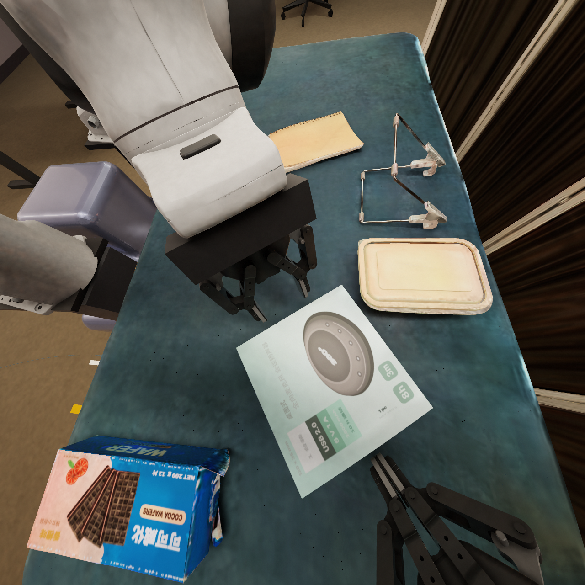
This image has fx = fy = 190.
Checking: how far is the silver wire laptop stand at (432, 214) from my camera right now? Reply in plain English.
It's about 33.1 centimeters away.
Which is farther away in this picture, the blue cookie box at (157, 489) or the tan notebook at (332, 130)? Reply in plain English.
The tan notebook is more distant.
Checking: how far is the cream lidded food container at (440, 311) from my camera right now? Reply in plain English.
It's 26.9 centimeters away.
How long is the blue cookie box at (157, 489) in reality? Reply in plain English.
23.1 centimeters.
